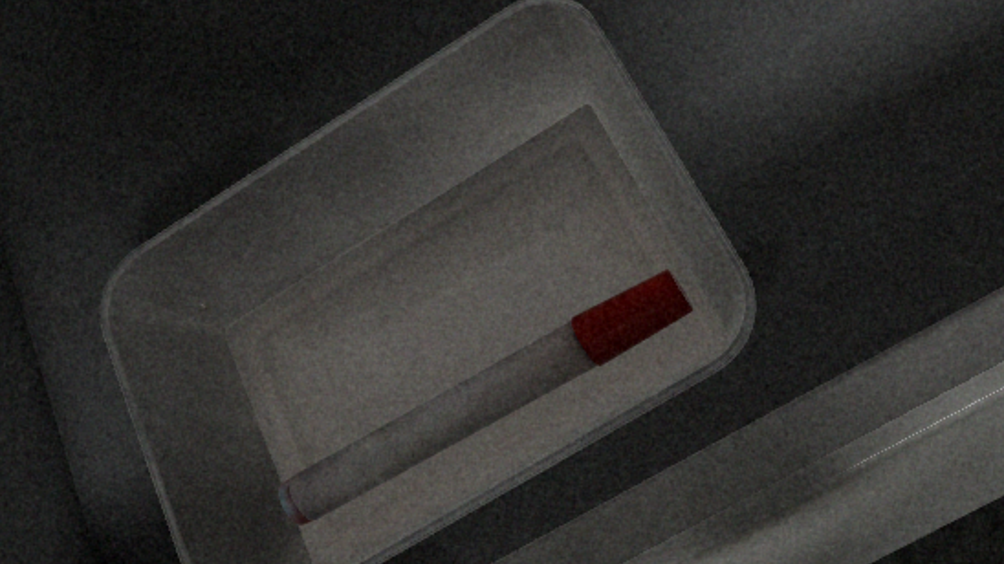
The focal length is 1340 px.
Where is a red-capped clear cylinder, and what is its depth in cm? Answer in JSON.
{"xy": [612, 337], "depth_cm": 36.6}
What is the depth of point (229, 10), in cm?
47.2
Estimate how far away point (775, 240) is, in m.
0.37
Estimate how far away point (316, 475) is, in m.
0.39
